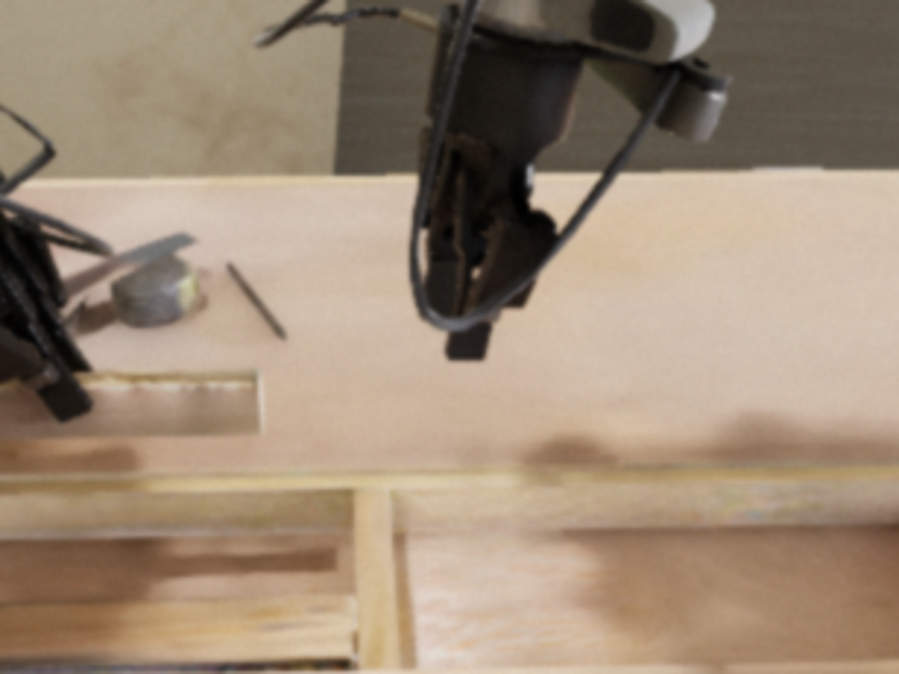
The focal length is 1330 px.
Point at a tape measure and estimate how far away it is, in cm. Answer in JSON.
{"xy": [150, 294], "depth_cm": 99.9}
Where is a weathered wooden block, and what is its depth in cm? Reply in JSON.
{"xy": [191, 405], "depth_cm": 76.1}
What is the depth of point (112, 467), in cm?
85.9
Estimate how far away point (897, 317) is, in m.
1.03
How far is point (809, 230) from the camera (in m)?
1.16
